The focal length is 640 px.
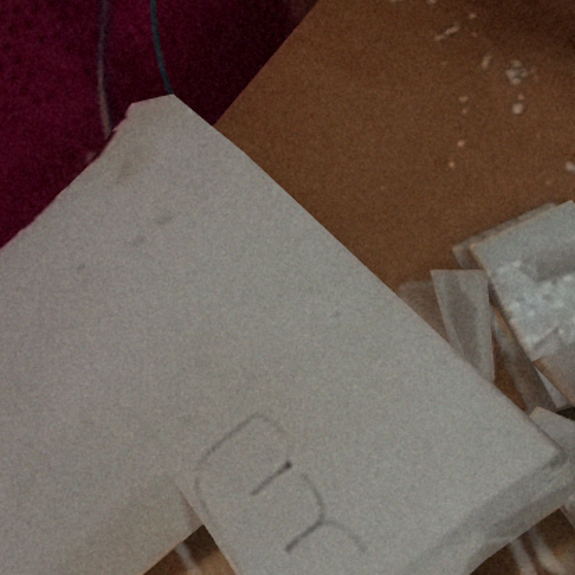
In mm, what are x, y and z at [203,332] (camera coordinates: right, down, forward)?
(-32, 17, 247)

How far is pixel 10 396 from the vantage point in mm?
269

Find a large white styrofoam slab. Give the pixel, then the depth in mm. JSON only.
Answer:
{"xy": [302, 457], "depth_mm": 211}

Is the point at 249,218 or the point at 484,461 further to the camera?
the point at 249,218

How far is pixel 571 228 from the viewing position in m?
0.28

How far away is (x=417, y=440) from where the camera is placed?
19.9cm

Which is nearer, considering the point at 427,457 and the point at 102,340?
the point at 427,457

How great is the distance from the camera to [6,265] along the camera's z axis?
304 mm

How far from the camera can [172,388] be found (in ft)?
0.79

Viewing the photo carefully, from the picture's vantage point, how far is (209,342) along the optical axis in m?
0.24

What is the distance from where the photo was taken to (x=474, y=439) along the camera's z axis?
0.631ft

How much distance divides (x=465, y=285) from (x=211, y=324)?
108 mm

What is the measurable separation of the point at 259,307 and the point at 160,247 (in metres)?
0.06

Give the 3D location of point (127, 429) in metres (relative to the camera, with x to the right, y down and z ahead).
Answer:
(-0.060, 0.053, 0.241)

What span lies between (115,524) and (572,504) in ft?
0.53

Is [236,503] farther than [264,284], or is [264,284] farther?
[264,284]

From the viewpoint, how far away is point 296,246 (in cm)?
24.8

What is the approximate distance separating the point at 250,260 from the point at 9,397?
11.7 centimetres
